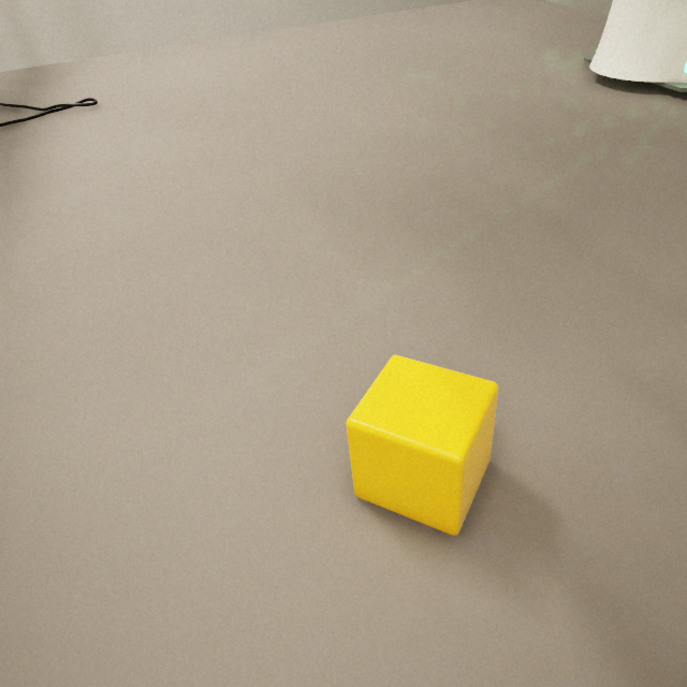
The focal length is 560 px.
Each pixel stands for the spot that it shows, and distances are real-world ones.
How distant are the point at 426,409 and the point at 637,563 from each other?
103 millimetres

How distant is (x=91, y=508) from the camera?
0.27 meters

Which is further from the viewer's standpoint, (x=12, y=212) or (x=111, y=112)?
(x=111, y=112)

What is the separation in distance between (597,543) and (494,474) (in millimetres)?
51

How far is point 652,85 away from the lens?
68.5 cm

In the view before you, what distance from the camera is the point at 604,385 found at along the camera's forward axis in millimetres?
302

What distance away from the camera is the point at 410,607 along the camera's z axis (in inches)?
8.62

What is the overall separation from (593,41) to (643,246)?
641mm

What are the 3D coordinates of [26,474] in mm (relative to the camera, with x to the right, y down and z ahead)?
(-162, 67, 288)

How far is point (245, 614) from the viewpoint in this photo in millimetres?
222

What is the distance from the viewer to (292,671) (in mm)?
205

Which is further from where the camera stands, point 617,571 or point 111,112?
point 111,112

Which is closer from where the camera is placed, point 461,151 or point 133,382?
point 133,382

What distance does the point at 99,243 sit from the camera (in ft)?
1.59

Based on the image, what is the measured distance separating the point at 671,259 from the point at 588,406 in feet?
0.55

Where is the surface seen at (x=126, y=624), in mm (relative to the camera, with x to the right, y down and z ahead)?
(-86, 111, 224)

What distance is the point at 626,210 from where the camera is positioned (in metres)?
0.45
